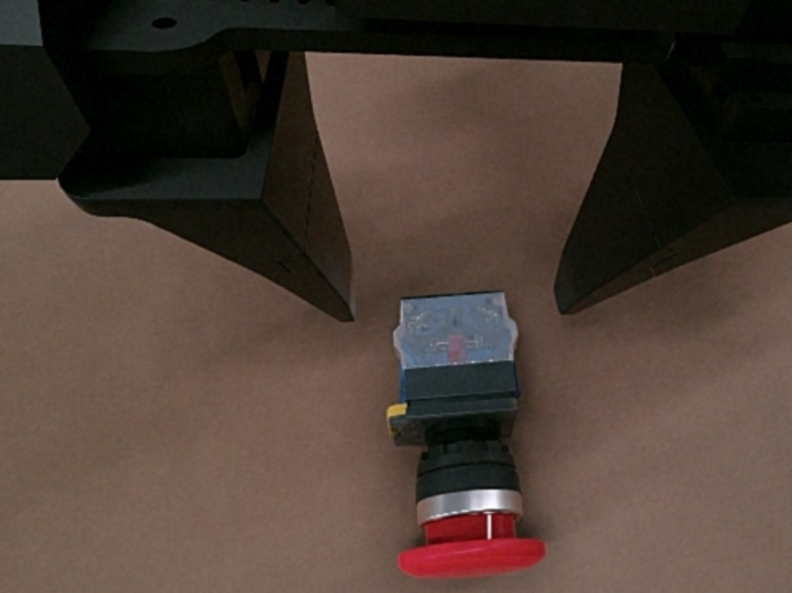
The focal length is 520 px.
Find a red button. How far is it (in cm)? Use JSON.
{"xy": [468, 466], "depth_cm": 13.4}
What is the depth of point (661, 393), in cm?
17.8
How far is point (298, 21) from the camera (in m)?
0.070
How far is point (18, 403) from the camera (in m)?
0.175
